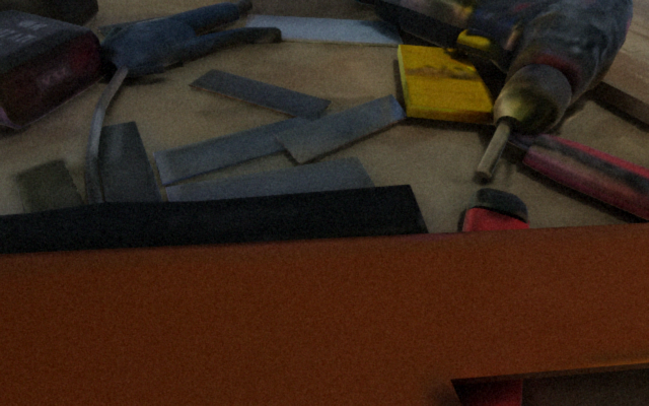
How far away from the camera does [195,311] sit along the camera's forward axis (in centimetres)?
12.8

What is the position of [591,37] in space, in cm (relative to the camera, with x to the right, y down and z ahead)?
(16.9, -10.5, 23.9)

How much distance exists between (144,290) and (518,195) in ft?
0.633

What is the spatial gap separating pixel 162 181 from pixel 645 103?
1.059 feet

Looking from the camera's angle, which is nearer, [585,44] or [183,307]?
[183,307]

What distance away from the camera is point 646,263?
152mm

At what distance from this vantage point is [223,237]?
0.163m

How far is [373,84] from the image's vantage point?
0.967 feet

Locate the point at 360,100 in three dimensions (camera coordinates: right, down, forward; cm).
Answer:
(2.6, -7.4, 27.6)

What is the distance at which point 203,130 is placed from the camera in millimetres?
240

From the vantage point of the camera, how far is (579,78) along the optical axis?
0.776 ft

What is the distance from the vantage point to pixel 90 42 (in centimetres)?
25.7

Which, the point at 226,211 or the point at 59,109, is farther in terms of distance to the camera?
the point at 59,109

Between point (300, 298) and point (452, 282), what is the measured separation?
57 millimetres

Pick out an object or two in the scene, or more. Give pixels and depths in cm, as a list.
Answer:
- yellow block [439, 79]: 27.8 cm
- grey strip [215, 148]: 22.4 cm

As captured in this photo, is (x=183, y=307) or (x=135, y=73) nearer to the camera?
(x=183, y=307)

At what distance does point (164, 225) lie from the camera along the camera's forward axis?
16.4 cm

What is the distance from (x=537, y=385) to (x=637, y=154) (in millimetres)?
192
